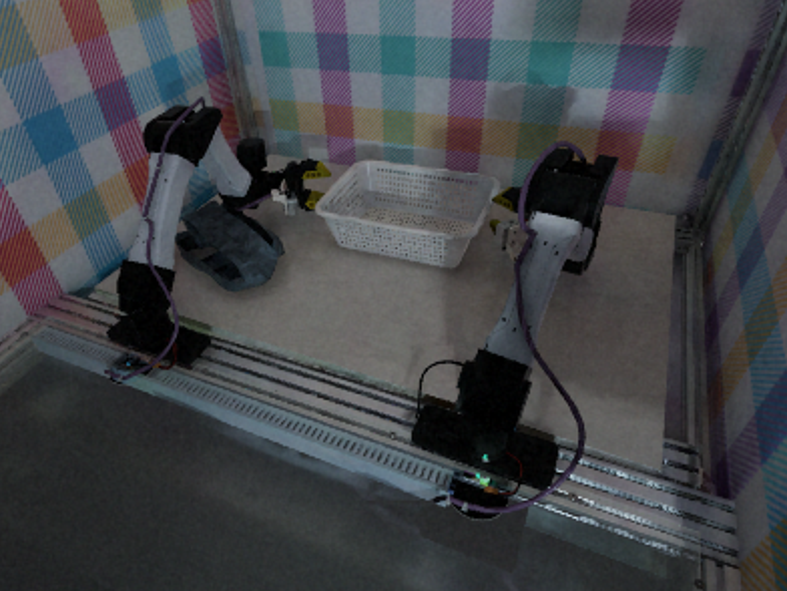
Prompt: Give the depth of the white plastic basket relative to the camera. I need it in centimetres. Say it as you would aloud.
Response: one hundred sixteen centimetres

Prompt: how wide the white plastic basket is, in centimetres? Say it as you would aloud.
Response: thirty-six centimetres

